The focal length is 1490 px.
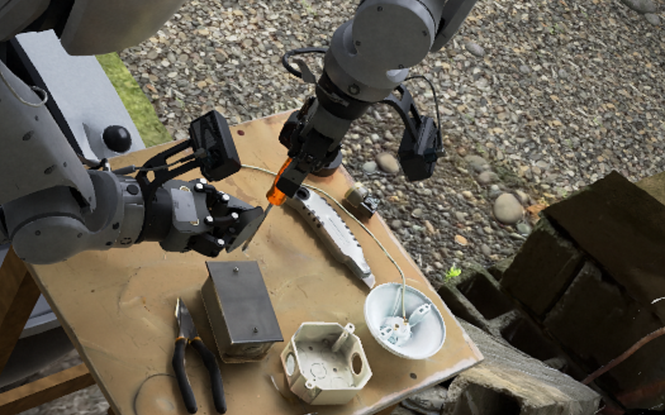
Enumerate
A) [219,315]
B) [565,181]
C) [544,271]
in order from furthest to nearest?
1. [565,181]
2. [544,271]
3. [219,315]

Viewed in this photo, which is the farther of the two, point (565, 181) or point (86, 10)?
point (565, 181)

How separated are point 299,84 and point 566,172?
0.67 m

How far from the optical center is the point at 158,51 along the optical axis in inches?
120.79

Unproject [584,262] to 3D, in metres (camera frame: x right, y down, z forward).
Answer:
(0.449, 0.098, 2.654)

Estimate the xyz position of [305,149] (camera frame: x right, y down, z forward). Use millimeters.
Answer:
(-26, -57, 1477)

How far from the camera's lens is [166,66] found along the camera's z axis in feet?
10.01

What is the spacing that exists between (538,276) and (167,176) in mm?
1329

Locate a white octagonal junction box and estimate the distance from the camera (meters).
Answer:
[318,359], 1.717 meters

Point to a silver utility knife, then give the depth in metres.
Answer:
(335, 227), 1.842 metres

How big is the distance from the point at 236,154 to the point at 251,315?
23.2 cm

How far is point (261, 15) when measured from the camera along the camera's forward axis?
10.758 ft

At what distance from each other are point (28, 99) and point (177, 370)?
1.255 ft

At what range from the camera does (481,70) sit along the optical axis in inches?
137.81

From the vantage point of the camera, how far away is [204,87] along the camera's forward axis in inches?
120.41

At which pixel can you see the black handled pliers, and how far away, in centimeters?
[210,359], 163.6 centimeters

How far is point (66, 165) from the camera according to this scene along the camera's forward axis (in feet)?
4.65

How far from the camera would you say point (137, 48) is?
119.90 inches

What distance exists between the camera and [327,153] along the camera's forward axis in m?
1.50

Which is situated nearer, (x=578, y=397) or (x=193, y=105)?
(x=578, y=397)
